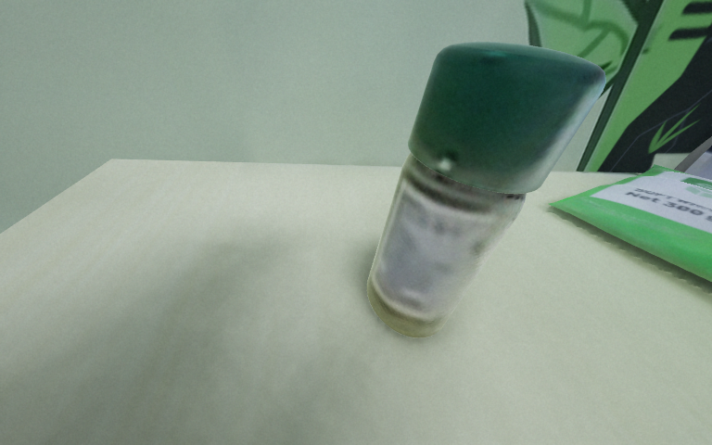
camera to the surface at (584, 74) distance pls
I need it in cm.
Answer: 4.2cm
Distance of the surface at (434, 100) from the lens (cm)?
Answer: 5.6cm
Any idea how far the surface at (392, 272) is from the surface at (591, 191) (cm)?
Answer: 19.9cm
What is the depth value of the surface at (591, 191) (cm)?
Answer: 17.4cm
Estimate how far the surface at (425, 299) lies from the surface at (434, 100) in the physical scene. I need it in cm.
Answer: 6.1cm
Let me know the depth of the surface at (442, 217). I need it in cm.
Answer: 6.2cm
Please tell me the depth of the surface at (425, 92) as seen from the camera. I need it in cm.
Answer: 6.1cm
What's the camera's distance to the surface at (425, 299) (cm)?
Answer: 7.7cm
